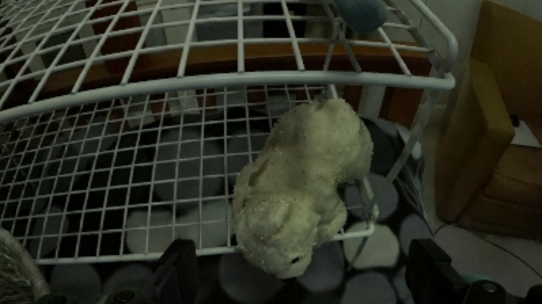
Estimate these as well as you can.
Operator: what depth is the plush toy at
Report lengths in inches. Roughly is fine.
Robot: Roughly 10 in from the viewpoint.
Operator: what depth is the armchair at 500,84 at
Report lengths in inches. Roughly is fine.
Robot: Roughly 52 in from the viewpoint.
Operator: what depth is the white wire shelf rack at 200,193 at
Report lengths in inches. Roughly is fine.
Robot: Roughly 13 in from the viewpoint.
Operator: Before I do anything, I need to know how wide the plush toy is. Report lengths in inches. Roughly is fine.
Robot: The plush toy: about 4 in.
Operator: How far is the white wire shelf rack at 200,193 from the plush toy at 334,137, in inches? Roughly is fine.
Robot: It's about 6 in.
